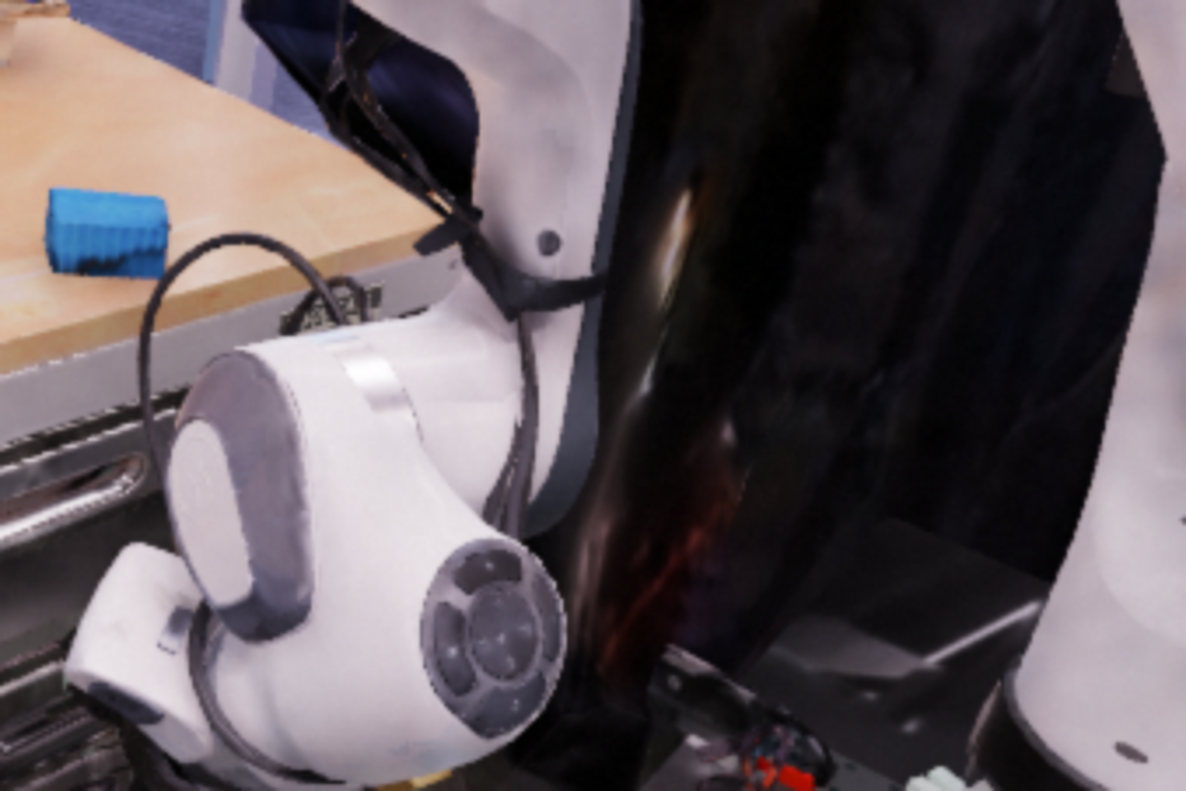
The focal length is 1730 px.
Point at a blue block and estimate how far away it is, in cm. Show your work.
Pixel: (99, 225)
Edge pixels: (46, 229), (167, 241)
Apparent span = √((167 − 46)² + (241 − 229)²) = 122 px
Actual span ≈ 6.4 cm
Distance = focal length × actual span ÷ apparent span = 1730 × 6.4 ÷ 122 = 90.8 cm
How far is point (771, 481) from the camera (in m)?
1.859
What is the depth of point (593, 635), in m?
2.067
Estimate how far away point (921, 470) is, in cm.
182.5
